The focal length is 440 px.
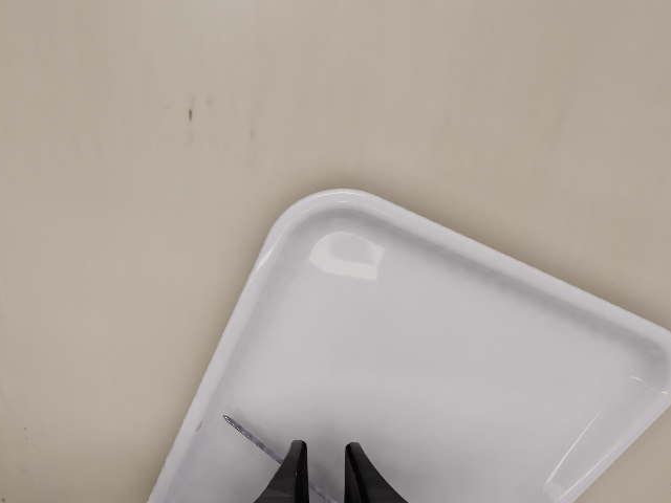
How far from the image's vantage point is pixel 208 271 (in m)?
0.18

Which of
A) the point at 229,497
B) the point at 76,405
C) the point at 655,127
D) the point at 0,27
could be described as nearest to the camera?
the point at 0,27

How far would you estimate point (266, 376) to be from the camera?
20.2 cm

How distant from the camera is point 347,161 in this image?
0.556ft

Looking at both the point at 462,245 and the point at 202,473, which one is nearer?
the point at 462,245

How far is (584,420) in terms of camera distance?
8.60 inches

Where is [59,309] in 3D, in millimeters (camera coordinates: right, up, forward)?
(-124, -26, 189)

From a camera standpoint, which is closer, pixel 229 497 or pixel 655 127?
pixel 655 127

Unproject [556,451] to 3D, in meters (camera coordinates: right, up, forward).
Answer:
(0.110, -0.099, 0.226)

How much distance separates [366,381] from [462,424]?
5.4cm

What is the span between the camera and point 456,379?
0.21 metres

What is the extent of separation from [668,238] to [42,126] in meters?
0.25

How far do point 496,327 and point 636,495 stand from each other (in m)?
0.14

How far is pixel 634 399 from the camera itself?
8.23 inches

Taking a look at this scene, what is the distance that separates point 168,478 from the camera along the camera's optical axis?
213 mm

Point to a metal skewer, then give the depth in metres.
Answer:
[266, 451], 0.205 metres

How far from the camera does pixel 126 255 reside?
7.11 inches

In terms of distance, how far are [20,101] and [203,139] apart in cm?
6.8
